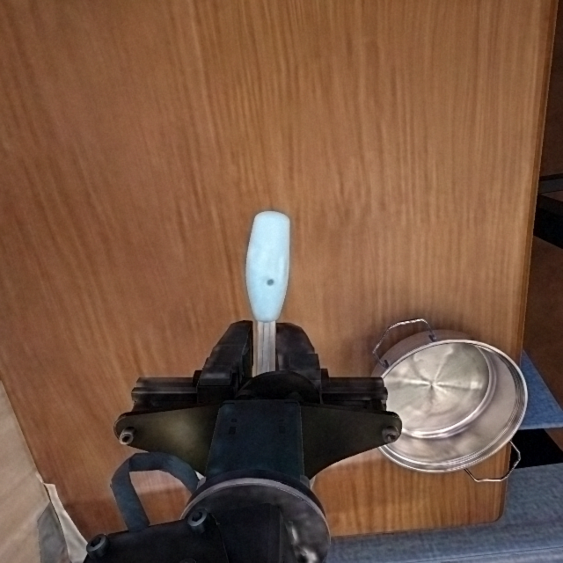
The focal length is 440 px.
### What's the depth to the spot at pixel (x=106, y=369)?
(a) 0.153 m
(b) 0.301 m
b

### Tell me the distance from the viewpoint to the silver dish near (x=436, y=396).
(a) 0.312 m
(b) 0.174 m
a

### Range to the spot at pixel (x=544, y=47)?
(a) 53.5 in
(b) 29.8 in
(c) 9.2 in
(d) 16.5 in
c

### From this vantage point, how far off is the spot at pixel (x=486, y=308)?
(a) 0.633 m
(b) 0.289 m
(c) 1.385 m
b

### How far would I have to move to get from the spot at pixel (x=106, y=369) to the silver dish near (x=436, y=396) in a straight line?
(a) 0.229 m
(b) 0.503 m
a

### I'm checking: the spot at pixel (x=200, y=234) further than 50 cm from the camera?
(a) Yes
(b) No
b

